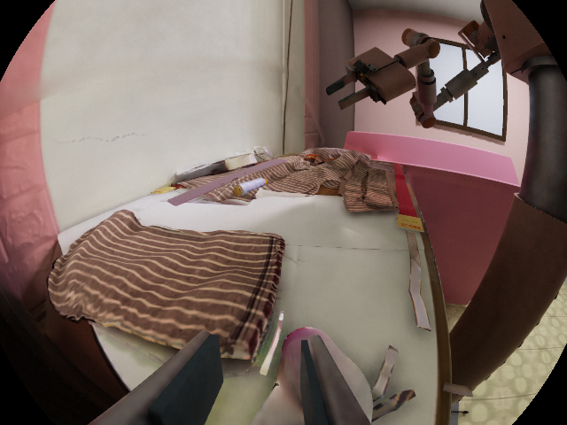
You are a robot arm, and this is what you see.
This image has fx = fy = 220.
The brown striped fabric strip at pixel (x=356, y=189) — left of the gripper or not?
No
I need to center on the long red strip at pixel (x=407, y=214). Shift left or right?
Right
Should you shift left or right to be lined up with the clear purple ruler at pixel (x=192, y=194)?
Left
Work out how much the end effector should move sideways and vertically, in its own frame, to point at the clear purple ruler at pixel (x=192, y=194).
Left by 13.2 centimetres and up by 11.2 centimetres
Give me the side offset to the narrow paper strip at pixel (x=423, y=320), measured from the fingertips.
Right by 8.8 centimetres
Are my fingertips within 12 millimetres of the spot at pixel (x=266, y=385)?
No
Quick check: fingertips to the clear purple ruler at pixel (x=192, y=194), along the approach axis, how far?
About 23.6 centimetres
